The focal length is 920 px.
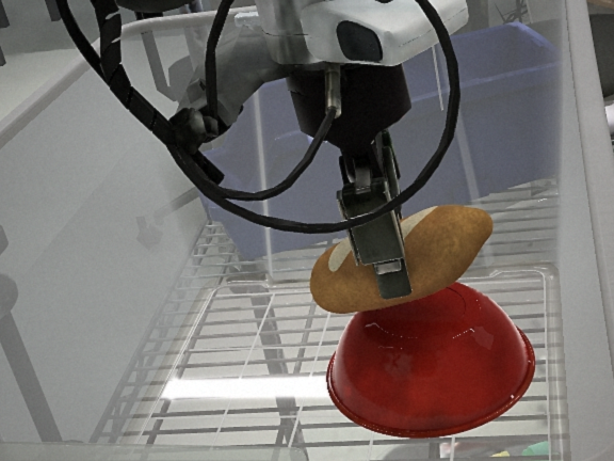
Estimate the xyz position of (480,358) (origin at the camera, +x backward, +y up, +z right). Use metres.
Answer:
(-0.641, -0.089, 0.121)

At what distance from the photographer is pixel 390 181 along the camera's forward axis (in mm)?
598

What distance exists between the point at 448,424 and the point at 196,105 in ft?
0.924

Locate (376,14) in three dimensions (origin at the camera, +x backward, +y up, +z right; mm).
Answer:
(-505, 119, 39)

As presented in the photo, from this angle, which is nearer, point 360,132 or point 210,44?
point 210,44

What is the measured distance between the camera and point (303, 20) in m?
0.527

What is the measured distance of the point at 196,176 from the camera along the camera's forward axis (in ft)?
1.675

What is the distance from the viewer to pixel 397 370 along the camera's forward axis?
64.2 cm

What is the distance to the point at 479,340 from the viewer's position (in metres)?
0.647

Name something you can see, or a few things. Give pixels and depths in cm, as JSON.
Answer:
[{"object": "toy bread loaf", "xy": [439, 241], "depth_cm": 62.2}, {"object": "red bowl", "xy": [415, 359], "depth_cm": 63.9}]

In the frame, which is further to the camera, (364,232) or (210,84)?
(364,232)

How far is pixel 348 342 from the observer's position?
26.91 inches

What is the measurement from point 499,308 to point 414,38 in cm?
26.4

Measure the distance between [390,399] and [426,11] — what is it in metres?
0.294

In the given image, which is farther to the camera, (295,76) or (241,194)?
(295,76)

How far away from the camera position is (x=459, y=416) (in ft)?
2.083

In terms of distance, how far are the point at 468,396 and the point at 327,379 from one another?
0.121m

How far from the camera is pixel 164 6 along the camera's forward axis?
20.31 inches
